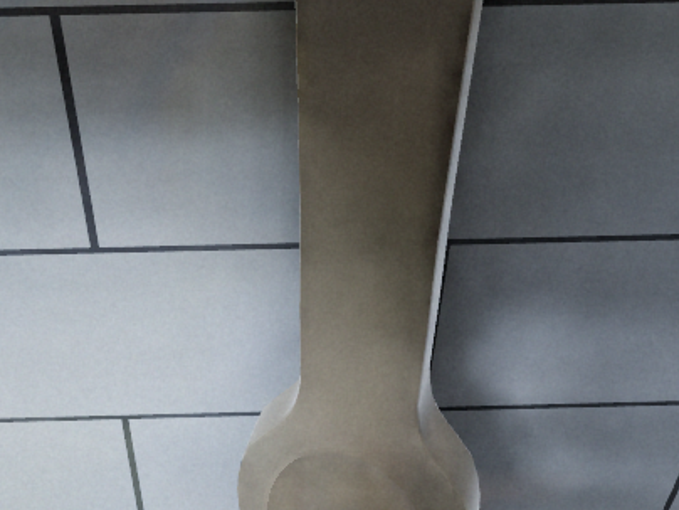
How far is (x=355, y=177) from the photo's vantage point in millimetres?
101

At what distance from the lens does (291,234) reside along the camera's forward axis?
0.14m

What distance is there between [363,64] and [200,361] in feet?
0.24

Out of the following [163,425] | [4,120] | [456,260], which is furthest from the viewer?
[163,425]

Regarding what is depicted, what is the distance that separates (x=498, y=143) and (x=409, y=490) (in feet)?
0.16

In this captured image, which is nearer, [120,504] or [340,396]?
[340,396]

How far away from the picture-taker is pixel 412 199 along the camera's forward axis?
101mm

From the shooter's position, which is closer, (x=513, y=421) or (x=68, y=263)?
(x=68, y=263)

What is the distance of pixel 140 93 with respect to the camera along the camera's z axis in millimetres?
119

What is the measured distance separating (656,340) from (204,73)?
0.275ft

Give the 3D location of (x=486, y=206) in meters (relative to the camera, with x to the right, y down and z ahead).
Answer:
(0.020, -0.007, 0.135)

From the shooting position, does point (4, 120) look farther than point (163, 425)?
No

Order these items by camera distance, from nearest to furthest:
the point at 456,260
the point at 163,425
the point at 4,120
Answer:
the point at 4,120 < the point at 456,260 < the point at 163,425

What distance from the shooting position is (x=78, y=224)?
132mm

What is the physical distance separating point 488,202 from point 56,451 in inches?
3.35

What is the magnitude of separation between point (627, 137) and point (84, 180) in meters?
0.07

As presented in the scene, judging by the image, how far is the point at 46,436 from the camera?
0.16 metres

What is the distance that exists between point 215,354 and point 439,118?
71 mm

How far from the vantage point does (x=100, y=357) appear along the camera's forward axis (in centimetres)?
15.0

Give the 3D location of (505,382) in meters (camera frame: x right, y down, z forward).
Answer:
(0.027, 0.021, 0.161)

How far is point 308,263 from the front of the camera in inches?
4.35

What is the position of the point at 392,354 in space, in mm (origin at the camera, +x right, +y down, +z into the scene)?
(6, 12, 117)

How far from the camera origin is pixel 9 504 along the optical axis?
0.573ft
